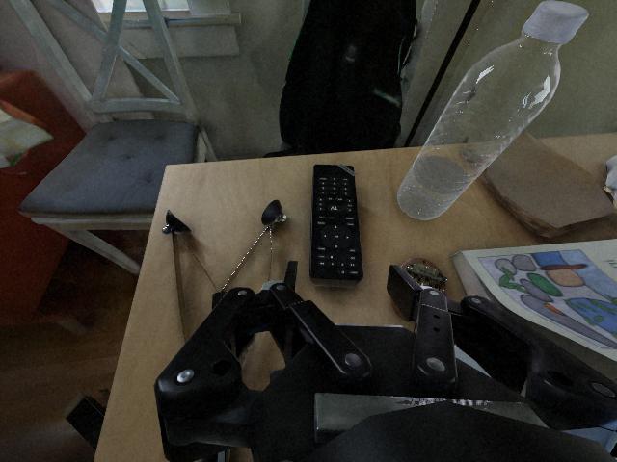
For the fingers to point straight at the flat brown paper bag located at x=558, y=188, how much horizontal and vertical travel is needed? -> To face the flat brown paper bag located at x=558, y=188 head-on, the hand should translate 301 millimetres to the right and 50 millimetres up.
How big a vertical shift, in the end effector's frame, aims the gripper at the bottle located at x=520, y=97? -> To bring the jaws onto the bottle located at x=520, y=97 vertically in the wrist view, the gripper should travel 121 millimetres up.
How far should you strafe to line up with the bottle located at x=520, y=97? -> The off-center distance of the bottle located at x=520, y=97 from the gripper centerline is 120 millimetres to the right.
Would you say the black remote located at x=340, y=215 is less than 200 millimetres from the gripper's fingertips? -> Yes.
Is the robot's tool lined up with pixel x=300, y=259, allowing 20 millimetres of error? -> No.
